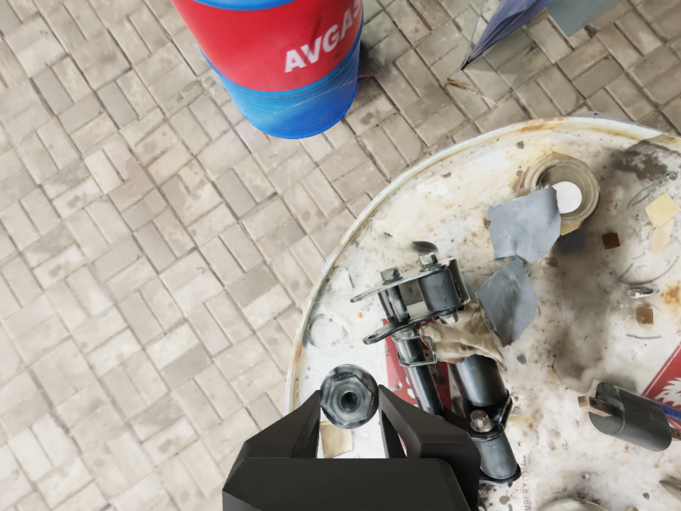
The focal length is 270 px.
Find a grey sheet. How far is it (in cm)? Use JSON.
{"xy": [521, 237], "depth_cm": 28.0}
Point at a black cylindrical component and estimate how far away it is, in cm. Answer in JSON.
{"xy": [652, 422], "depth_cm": 24.2}
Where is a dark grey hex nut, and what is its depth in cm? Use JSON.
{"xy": [360, 400], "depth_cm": 15.5}
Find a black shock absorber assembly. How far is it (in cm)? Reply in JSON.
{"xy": [489, 411], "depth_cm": 22.9}
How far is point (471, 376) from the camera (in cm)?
24.1
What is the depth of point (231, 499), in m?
0.076
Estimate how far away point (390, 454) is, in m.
0.133
